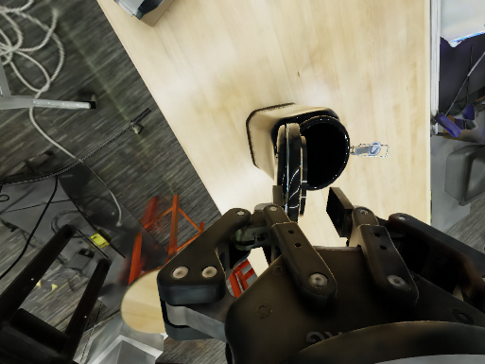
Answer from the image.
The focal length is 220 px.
How much must you move, and which ways, to put your fingers on pixel 140,49 (centimetres)? Answer in a sentence.
The fingertips will meet pixel 140,49 after a gripper-frame move of 21.5 cm left, 14.2 cm up and 20.7 cm forward.

Where does pixel 270,171 sit laterally compared with the fingertips (centimetres)? Answer in a sentence.
In the left-right direction, pixel 270,171 is displaced from the claw by 2.2 cm left.

How far the fingers are from the black square jar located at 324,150 (centimetres)? Answer in a sentence.
Measured from the fingertips, the black square jar is 23.4 cm away.

Along the approach direction, how far must the gripper still advance to reach pixel 292,33 (centimetres)? Answer in a sentence.
Looking down the gripper's axis, the fingertips are behind pixel 292,33 by 29.3 cm.

In the approach direction, what's the distance between the fingertips and pixel 270,171 (centimetres)? Answer in a sentence.
The fingertips would draw level with pixel 270,171 after a forward move of 17.2 cm.

Find how much pixel 292,33 is above or below the end effector axis, per the wrist camera. I need it in centimetres. Answer in a sentence.
On the wrist cam picture, pixel 292,33 is away from where the fingers aim, vertically, by 18.3 cm up.

